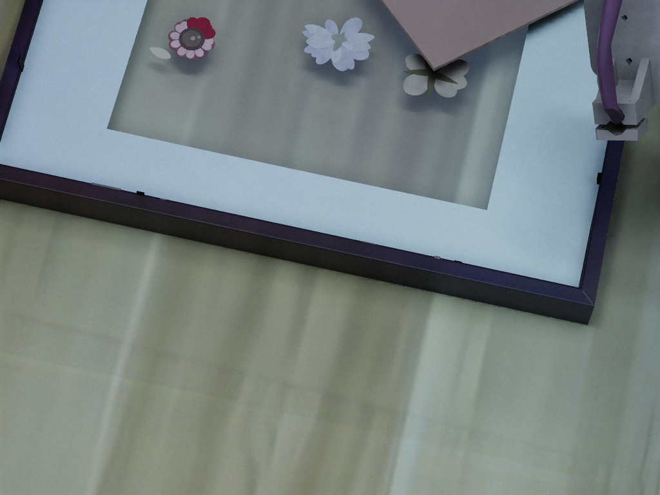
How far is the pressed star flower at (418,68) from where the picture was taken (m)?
1.27 metres
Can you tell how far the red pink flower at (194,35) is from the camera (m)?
1.27 metres
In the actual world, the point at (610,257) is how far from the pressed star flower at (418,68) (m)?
0.14 metres
